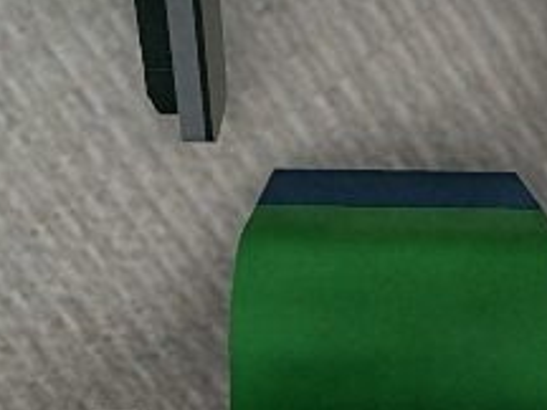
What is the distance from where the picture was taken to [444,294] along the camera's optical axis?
0.162m

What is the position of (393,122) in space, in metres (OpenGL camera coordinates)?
(0.031, 0.021, -0.227)

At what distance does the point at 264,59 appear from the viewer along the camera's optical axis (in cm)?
22.6

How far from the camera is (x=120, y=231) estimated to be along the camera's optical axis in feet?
0.793

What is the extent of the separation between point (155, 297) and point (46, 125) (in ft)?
0.174

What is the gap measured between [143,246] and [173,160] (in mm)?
25

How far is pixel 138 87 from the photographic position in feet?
0.760

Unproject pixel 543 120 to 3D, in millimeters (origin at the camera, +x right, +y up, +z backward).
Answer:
(69, 22, -222)

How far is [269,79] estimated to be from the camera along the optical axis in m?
0.227

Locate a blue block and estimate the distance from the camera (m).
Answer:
[490, 193], 0.204 m

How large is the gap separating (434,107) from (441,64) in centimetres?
1.1

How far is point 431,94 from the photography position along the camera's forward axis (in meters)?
0.224

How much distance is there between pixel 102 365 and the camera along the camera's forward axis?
25.2 centimetres

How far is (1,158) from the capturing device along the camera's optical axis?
0.788 feet
